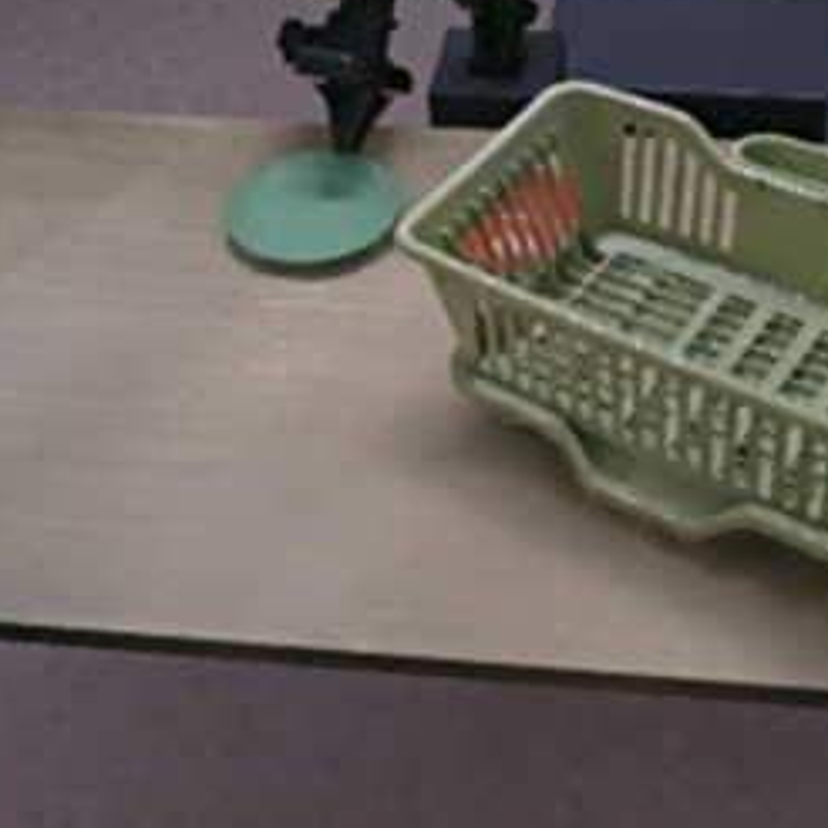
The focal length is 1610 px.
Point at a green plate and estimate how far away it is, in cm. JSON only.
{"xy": [264, 210], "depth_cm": 164.4}
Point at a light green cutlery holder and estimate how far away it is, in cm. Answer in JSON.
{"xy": [772, 159], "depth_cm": 146.1}
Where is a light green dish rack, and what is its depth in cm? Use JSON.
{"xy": [654, 311], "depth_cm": 143.2}
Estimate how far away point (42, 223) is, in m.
1.65
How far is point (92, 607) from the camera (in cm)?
127.5
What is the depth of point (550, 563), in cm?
128.5
